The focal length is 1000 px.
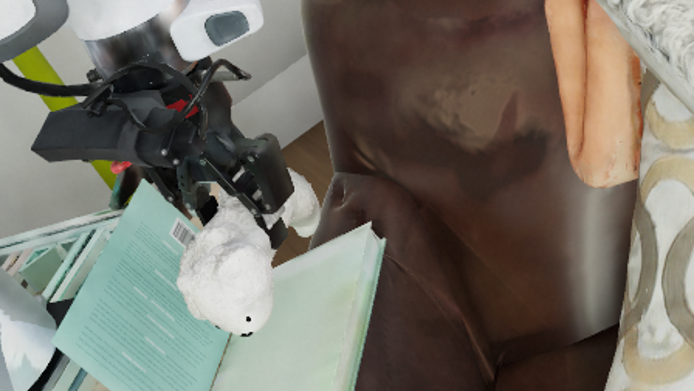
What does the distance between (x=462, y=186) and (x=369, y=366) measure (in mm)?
231

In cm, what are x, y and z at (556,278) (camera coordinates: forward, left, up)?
(101.5, -21.0, -8.4)

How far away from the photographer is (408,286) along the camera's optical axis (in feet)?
3.348

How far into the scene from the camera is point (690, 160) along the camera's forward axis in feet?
2.576

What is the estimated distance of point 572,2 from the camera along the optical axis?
862 millimetres

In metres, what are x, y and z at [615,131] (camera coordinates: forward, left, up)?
(0.873, -0.228, 0.054)

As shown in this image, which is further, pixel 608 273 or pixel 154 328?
pixel 608 273

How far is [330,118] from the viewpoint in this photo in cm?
114.2

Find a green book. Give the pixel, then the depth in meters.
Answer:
[168,348], 0.909 meters

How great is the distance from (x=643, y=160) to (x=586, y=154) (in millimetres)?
60

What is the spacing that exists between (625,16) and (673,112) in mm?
106

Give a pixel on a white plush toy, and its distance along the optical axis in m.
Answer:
(230, 252), 0.779 m

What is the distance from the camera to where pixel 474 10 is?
3.351ft

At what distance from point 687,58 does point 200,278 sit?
0.387 m

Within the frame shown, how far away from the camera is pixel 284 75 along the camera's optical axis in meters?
2.782

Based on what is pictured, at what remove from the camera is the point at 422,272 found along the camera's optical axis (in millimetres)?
1049

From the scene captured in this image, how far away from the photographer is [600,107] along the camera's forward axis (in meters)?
0.865

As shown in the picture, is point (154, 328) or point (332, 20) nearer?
point (154, 328)
